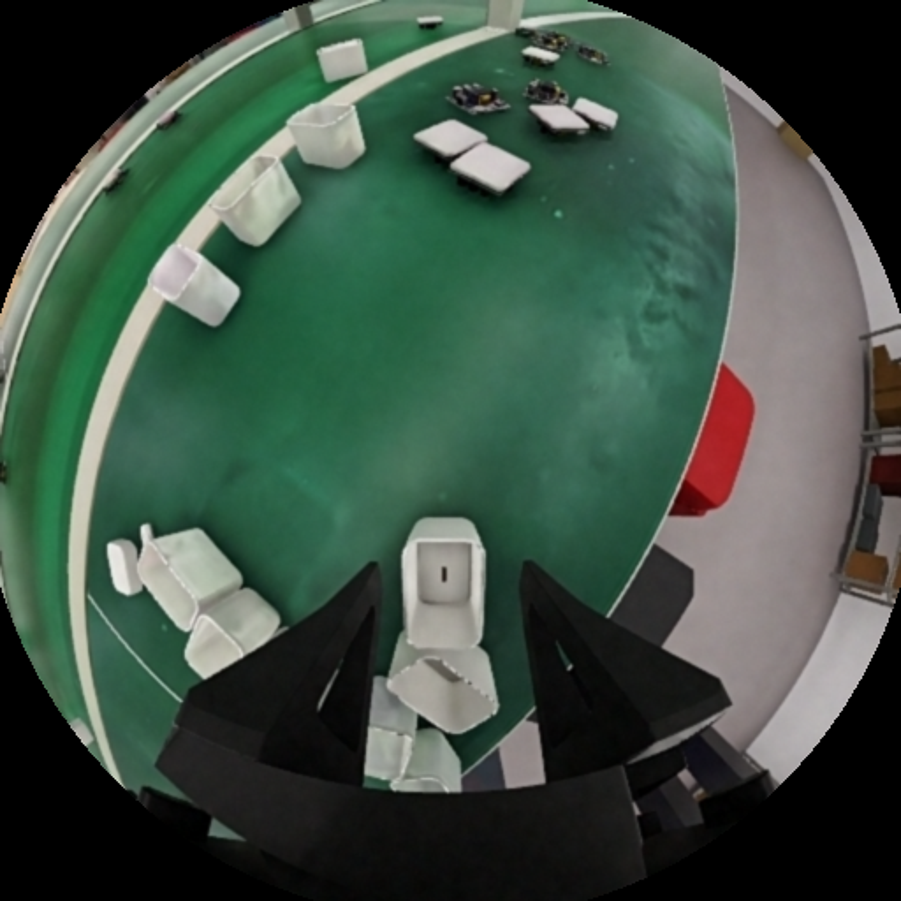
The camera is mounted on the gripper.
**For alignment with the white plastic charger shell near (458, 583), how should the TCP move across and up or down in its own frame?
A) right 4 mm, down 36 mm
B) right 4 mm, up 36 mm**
A)

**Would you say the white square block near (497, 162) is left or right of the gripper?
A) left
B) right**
B)

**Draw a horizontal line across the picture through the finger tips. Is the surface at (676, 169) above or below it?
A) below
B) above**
B)

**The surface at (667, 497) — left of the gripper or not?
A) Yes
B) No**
B)

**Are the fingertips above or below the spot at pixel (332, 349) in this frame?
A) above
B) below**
B)

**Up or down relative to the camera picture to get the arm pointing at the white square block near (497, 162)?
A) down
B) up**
B)

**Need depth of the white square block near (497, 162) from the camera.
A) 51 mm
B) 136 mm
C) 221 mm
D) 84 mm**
B)

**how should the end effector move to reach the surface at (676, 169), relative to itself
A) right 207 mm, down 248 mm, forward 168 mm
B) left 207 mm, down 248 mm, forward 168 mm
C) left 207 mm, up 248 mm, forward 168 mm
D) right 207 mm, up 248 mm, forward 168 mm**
D)

